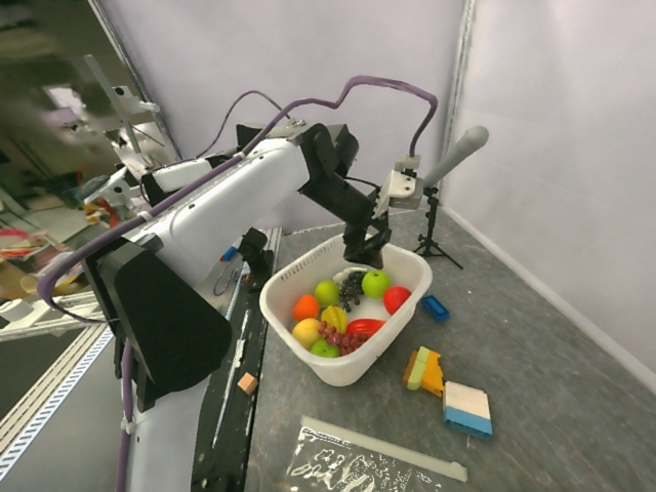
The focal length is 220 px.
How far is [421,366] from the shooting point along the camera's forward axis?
1.414ft

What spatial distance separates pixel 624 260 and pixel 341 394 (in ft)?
1.95

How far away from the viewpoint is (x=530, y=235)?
1.969 ft

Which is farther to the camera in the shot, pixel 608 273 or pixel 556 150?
pixel 556 150

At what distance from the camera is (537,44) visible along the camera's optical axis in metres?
0.50

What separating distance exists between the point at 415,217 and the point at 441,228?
116 millimetres

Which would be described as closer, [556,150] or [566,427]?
[566,427]

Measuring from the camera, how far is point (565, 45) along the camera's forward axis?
447mm

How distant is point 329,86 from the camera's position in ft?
2.42

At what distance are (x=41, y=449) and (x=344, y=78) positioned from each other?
1.19 meters

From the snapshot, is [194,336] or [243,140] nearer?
[194,336]

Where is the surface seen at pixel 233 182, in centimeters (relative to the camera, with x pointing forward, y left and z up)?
(20.1, 8.7, 5.8)

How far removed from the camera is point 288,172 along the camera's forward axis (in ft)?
0.81

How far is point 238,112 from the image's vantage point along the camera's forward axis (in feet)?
2.51

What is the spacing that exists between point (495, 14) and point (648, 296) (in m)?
0.74

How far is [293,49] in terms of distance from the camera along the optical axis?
678 mm

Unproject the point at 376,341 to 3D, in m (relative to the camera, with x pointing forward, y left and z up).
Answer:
(0.362, -0.080, -0.158)
